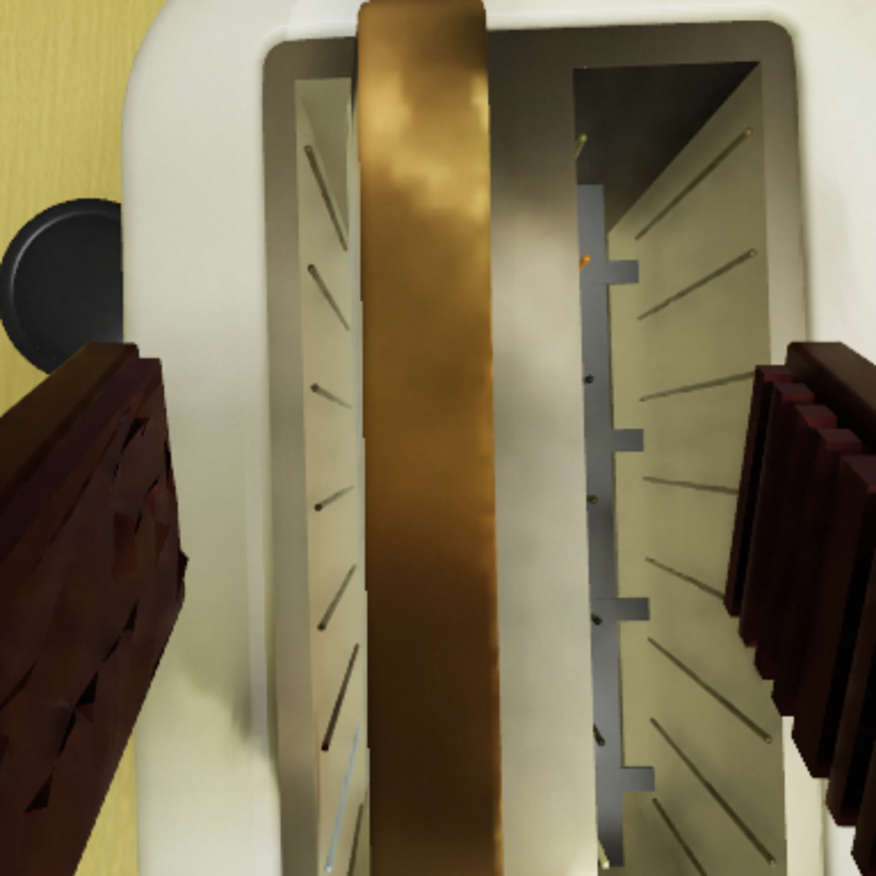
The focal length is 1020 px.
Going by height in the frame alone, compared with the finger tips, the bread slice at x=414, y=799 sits lower.
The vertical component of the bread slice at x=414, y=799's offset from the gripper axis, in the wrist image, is 5.6 cm down.
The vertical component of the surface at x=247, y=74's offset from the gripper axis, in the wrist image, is 2.5 cm up.
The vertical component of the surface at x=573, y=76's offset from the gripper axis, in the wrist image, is 2.4 cm up.
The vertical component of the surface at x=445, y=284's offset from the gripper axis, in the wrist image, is 0.2 cm up.
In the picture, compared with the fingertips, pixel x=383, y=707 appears lower.
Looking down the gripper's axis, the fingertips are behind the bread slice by 2.7 cm.
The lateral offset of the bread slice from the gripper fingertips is 0.3 cm left.
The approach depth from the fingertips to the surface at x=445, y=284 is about 5.4 cm.
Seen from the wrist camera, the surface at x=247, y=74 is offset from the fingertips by 2.9 cm left.
